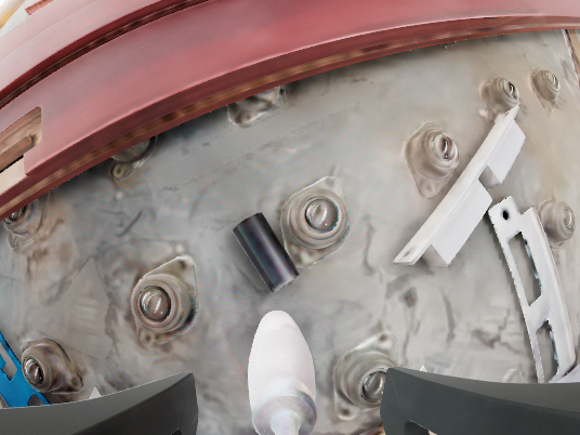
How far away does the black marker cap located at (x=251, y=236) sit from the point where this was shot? About 122mm
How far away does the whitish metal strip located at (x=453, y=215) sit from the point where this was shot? About 128mm
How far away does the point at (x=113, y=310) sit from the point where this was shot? About 125mm
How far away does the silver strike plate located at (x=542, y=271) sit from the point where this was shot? About 138mm
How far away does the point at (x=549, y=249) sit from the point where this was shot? About 140mm
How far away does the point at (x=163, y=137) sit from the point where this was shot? About 145mm
